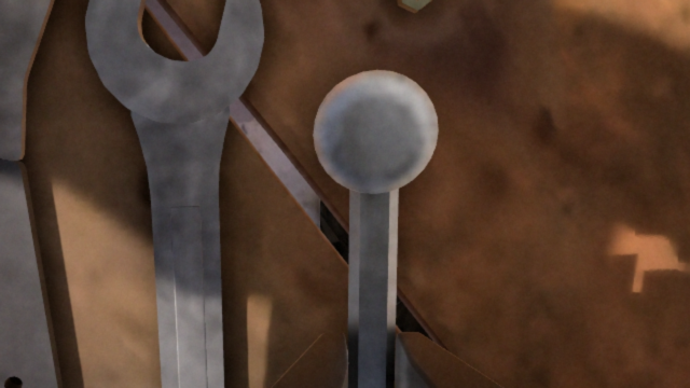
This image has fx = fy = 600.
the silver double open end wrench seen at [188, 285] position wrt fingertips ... 1.4 inches to the left, 0.3 inches up and 0.7 inches forward.
